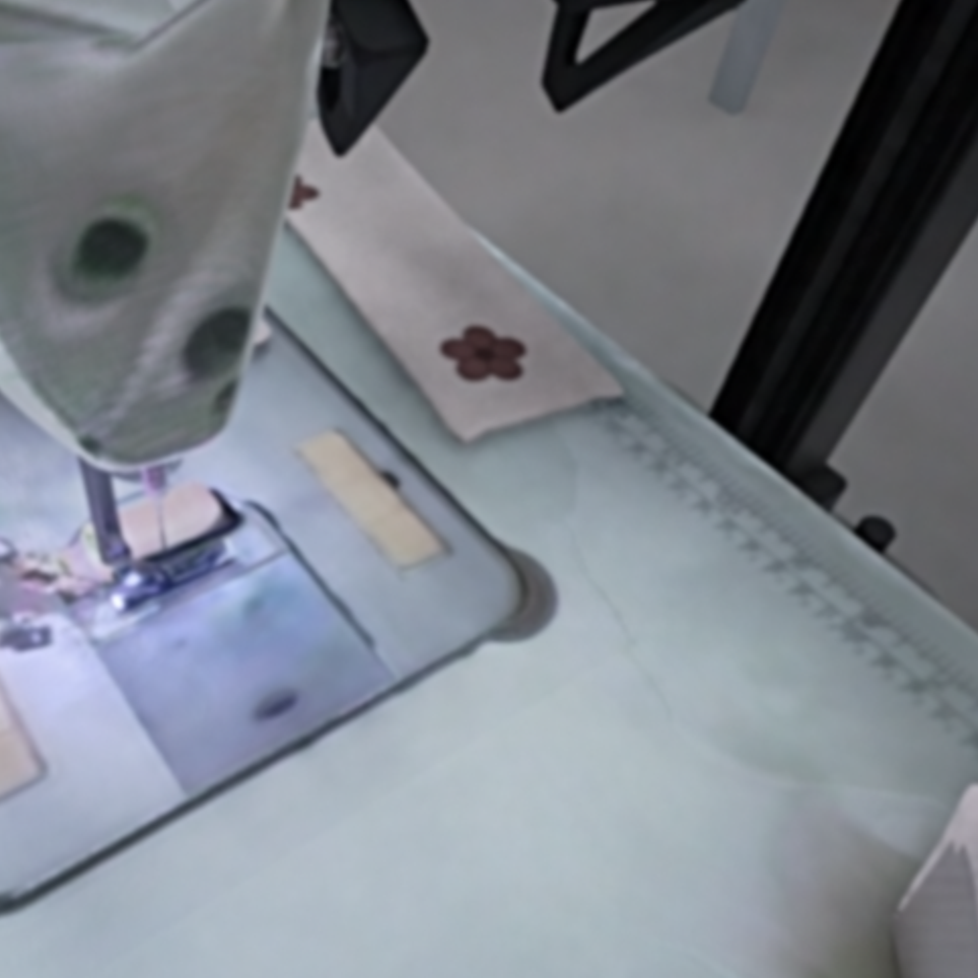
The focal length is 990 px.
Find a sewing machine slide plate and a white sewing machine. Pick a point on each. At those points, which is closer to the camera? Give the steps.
Sewing machine slide plate: at (278, 666), depth ≈ 26.6 cm
White sewing machine: at (106, 120), depth ≈ 15.1 cm
Comparison: 15.1 < 26.6
Closer to the camera: white sewing machine
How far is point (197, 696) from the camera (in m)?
0.258
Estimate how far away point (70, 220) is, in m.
0.160
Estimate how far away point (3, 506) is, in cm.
29.4
